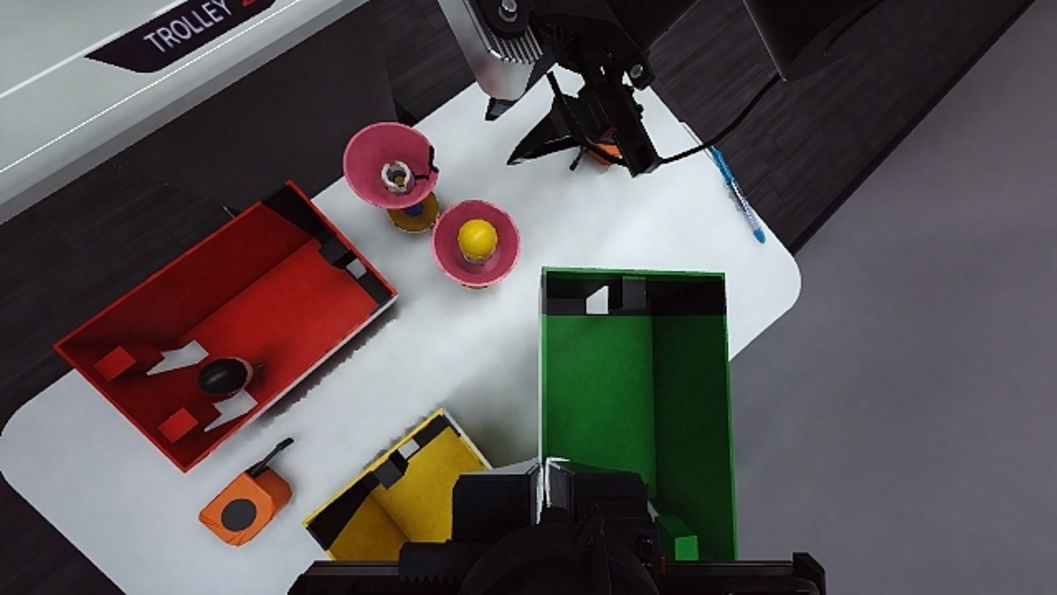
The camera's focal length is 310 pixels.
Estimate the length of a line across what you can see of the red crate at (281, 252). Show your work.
Physical size ~ 12.8 cm
Edges: (176, 258), (282, 394)
Apparent size = sqrt((282 - 176)**2 + (394 - 258)**2) = 172 px
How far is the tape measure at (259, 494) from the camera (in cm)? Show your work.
Physical size ~ 4.5 cm
Edges: (240, 474), (277, 513)
Apparent size = sqrt((277 - 240)**2 + (513 - 474)**2) = 54 px
Depth = focal length * physical size / apparent size = 310 * 4.5 / 54 = 25.8 cm
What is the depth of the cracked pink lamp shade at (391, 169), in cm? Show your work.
Physical size ~ 6.5 cm
Edges: (391, 122), (391, 207)
Apparent size = 207 - 122 = 85 px
Depth = focal length * physical size / apparent size = 310 * 6.5 / 85 = 23.7 cm
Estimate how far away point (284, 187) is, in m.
0.246
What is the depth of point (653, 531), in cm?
9.9
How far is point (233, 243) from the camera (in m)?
0.250
